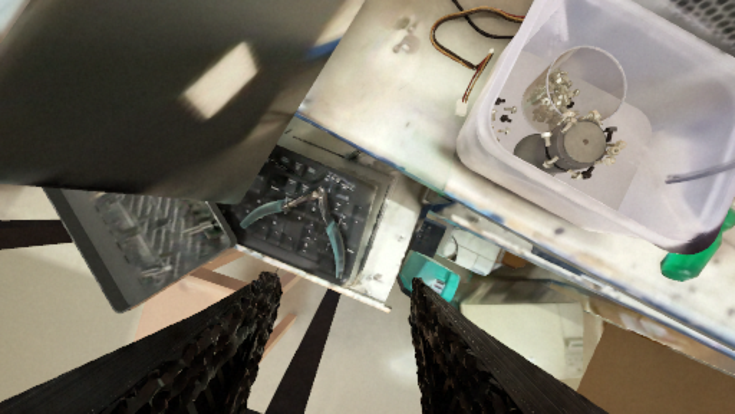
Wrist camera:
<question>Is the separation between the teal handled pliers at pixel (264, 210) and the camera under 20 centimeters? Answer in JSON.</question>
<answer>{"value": false}</answer>
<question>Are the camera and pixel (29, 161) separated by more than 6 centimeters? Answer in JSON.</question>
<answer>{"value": true}</answer>
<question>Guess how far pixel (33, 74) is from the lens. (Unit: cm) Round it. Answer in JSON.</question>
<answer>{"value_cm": 7}</answer>
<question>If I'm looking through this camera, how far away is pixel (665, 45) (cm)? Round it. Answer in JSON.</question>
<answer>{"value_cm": 17}</answer>
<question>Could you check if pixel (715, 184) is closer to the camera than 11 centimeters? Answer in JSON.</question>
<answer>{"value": false}</answer>
